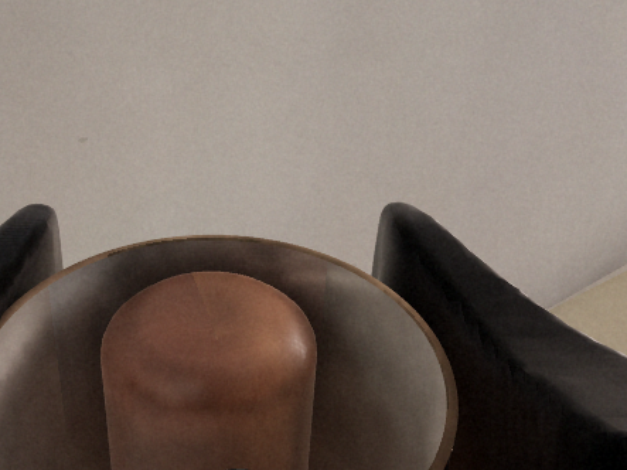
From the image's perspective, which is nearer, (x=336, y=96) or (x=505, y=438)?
(x=505, y=438)

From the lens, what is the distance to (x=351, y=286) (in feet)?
0.339

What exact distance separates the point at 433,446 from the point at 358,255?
38.9 centimetres

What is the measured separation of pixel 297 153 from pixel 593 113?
264 mm

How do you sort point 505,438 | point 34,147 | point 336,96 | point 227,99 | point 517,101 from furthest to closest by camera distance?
point 517,101 → point 336,96 → point 227,99 → point 34,147 → point 505,438

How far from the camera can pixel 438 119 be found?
47.3 centimetres

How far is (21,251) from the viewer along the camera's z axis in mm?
101

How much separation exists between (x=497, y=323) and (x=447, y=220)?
0.439 m

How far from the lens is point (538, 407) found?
0.072 meters

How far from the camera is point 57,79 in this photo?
1.025 feet

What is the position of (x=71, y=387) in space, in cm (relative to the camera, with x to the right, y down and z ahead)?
(-3.1, 2.0, 10.6)

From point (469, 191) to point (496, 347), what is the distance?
0.449 m

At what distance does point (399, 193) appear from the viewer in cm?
47.9

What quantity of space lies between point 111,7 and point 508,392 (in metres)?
0.275

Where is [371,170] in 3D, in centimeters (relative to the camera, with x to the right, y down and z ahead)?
(3.2, -3.5, 45.5)

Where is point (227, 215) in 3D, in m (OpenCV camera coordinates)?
(-0.042, -0.009, 0.400)

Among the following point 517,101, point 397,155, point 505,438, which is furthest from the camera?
point 517,101

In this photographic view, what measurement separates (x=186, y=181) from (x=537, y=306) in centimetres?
29.5

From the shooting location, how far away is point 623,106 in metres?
0.602

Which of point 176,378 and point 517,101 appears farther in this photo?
point 517,101

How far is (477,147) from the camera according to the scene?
0.510 metres

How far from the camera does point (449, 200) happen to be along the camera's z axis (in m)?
0.514

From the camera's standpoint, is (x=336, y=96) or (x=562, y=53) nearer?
(x=336, y=96)
